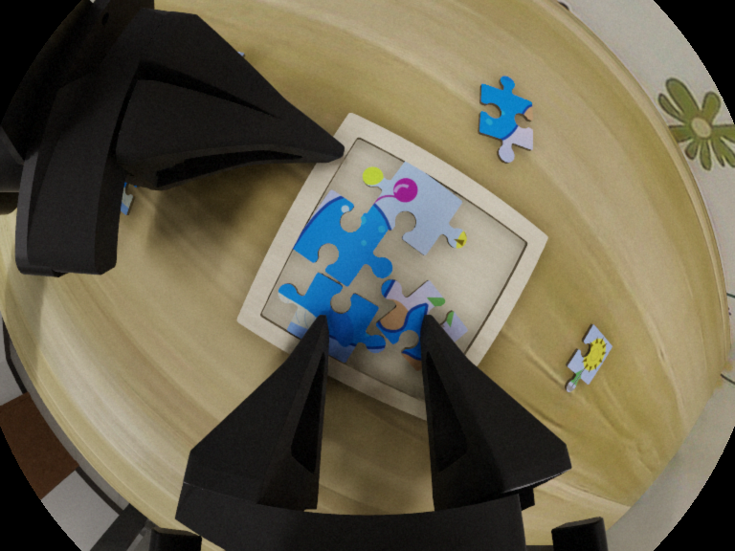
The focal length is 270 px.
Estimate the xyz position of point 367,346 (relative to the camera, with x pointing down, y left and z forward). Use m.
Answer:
(0.031, 0.000, 0.118)

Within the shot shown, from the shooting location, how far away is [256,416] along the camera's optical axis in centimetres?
5.5

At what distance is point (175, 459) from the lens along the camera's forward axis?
136 mm

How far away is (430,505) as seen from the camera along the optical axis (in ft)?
0.449

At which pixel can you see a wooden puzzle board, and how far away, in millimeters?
(495,251), 115 millimeters

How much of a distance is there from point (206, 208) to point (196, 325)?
61mm

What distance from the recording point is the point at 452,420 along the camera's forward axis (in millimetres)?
91

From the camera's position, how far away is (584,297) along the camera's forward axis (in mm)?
120

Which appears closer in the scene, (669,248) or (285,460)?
(285,460)

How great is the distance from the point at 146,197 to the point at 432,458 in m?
0.192

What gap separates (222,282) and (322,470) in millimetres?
121

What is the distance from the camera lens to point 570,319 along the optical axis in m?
0.122

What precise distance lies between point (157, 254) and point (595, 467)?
0.364 m

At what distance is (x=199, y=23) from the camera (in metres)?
0.039

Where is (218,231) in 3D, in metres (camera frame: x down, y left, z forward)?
(-0.021, 0.072, 0.118)

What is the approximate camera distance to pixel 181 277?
0.120m

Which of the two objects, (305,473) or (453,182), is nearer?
(305,473)
